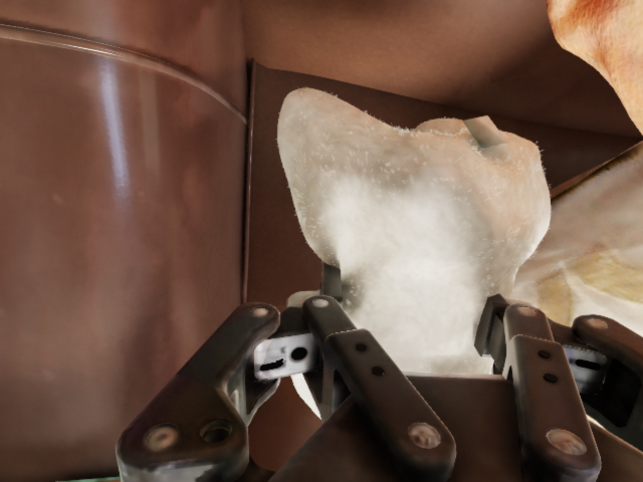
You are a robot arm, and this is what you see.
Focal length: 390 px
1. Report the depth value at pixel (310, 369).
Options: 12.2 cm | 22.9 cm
12.2 cm
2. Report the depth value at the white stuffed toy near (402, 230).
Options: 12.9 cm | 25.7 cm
12.9 cm
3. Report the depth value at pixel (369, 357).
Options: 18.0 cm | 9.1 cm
9.1 cm
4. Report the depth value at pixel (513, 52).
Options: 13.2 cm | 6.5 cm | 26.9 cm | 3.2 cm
26.9 cm
